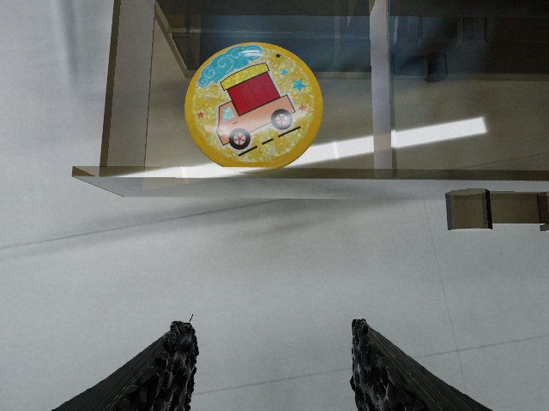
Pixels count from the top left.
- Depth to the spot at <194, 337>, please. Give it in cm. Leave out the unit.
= 9.9
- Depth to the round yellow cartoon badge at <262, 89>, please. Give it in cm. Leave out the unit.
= 10.4
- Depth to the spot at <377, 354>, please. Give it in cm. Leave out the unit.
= 8.0
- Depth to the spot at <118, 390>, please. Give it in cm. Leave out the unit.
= 6.2
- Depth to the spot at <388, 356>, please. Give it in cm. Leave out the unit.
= 7.6
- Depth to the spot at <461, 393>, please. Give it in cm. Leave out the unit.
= 6.1
